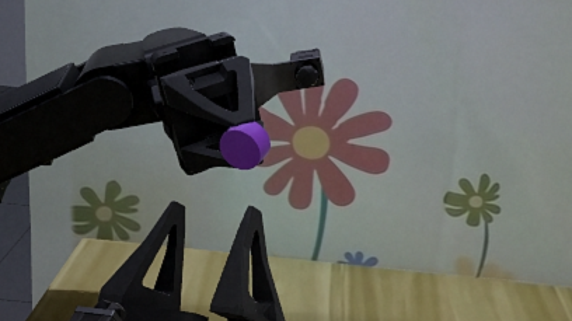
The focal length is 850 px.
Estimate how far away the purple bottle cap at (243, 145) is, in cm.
60.7
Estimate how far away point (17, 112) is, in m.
0.712
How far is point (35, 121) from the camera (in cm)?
71.0
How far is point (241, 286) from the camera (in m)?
0.503
